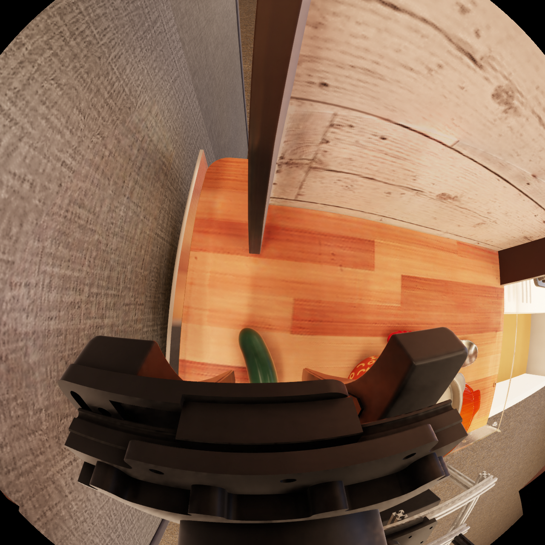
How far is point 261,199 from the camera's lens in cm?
10.8

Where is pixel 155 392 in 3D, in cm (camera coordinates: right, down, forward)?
(-2.0, 2.1, 3.4)

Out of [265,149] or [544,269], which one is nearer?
[265,149]

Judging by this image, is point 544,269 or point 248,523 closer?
point 248,523

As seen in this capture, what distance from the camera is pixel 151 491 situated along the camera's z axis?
0.03 meters

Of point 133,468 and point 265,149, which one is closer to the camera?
point 133,468

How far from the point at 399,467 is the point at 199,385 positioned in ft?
0.13

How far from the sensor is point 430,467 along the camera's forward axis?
0.03 metres

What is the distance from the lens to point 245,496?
3.0 centimetres

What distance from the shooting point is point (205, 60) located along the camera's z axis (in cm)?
21.9

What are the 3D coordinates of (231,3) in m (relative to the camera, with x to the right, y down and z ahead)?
(-0.073, -0.485, 0.230)

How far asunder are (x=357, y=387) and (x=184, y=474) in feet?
0.20

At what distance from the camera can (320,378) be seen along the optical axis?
0.353 ft

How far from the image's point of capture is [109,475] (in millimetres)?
24

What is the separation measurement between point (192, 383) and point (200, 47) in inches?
13.27

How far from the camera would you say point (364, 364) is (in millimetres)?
182

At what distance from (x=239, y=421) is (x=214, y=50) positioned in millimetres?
408

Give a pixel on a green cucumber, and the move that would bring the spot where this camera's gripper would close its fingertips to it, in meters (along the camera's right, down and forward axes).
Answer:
[251,342], offset (-0.012, -0.018, 0.016)
